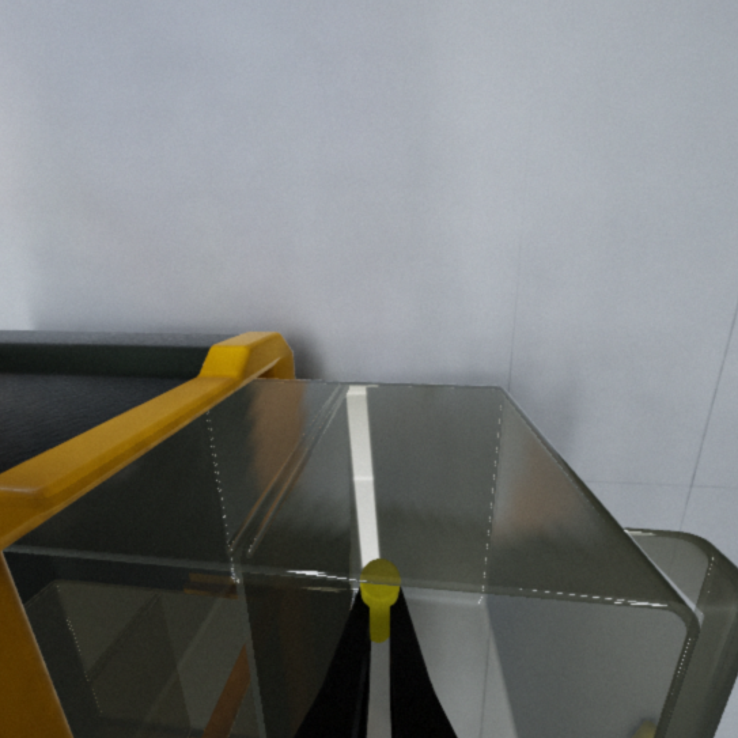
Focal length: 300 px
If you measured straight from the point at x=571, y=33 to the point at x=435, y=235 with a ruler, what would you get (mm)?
85 millimetres
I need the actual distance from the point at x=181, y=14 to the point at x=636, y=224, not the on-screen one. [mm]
203 millimetres
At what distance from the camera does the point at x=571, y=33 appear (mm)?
94 millimetres
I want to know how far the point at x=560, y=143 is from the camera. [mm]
106 millimetres
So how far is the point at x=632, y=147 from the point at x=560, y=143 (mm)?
27 millimetres
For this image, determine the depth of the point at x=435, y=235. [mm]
124 millimetres
